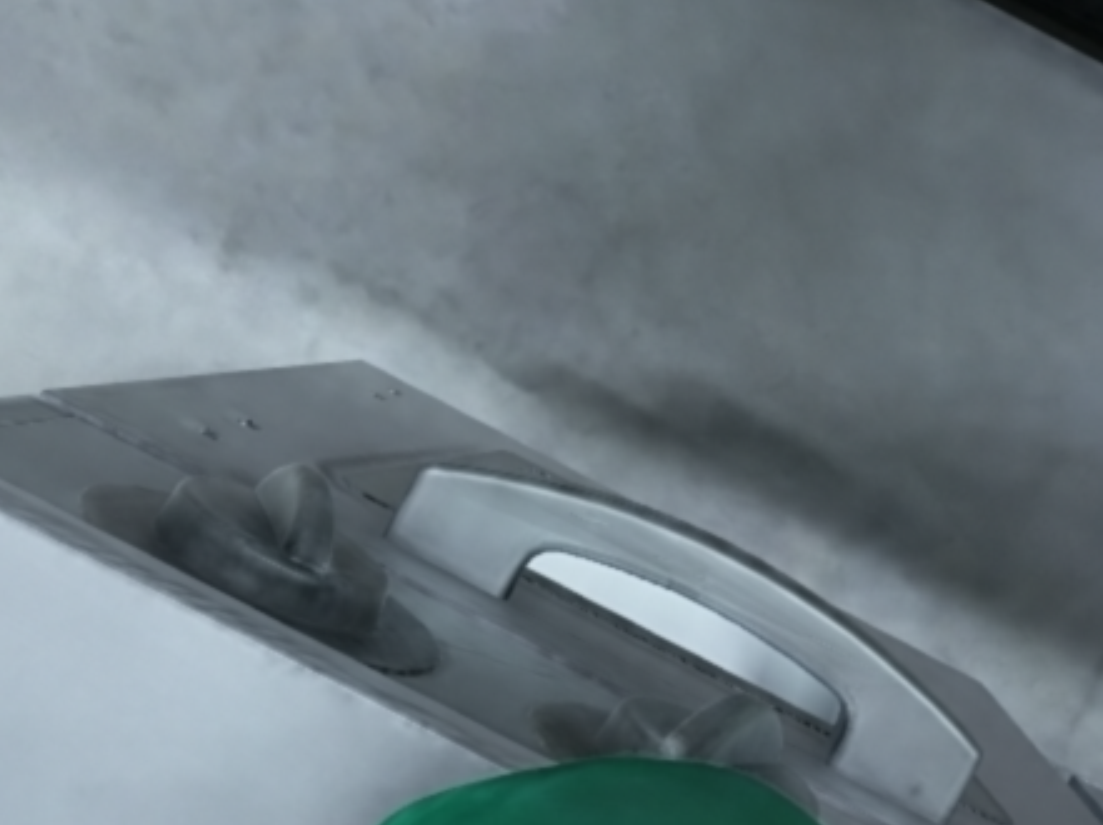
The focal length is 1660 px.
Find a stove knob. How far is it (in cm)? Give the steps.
Location: (346, 591)
Edges: (181, 482), (390, 586)
Size in pixels = sqrt((390 - 181)^2 + (586 - 482)^2) = 233 px
True size ≈ 3.5 cm
Depth = focal length * true size / size in pixels = 1660 * 3.5 / 233 = 24.9 cm
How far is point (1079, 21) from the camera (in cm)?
61.3
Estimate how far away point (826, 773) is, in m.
0.318
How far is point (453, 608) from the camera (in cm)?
29.9
